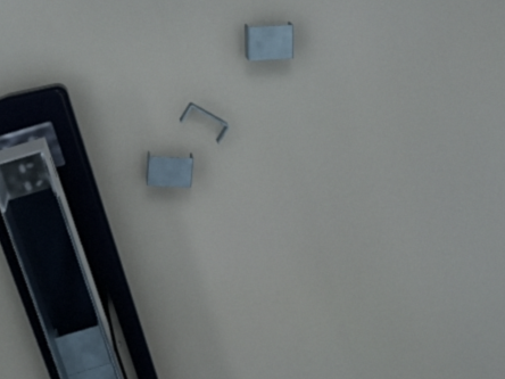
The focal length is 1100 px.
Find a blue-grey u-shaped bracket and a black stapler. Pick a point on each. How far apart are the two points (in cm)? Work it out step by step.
Blue-grey u-shaped bracket: at (274, 39), depth ~ 30.3 cm
Black stapler: at (90, 278), depth ~ 29.5 cm
Offset in the image plane ~ 8.2 cm
Depth offset = 30.3 - 29.5 = 0.8 cm
Straight-line distance = sqrt(offset in the image plane**2 + depth offset**2) = sqrt(8.2**2 + 0.8**2) = 8.2 cm
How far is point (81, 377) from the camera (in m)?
0.301
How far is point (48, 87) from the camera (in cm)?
30.2
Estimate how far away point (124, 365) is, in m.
0.300
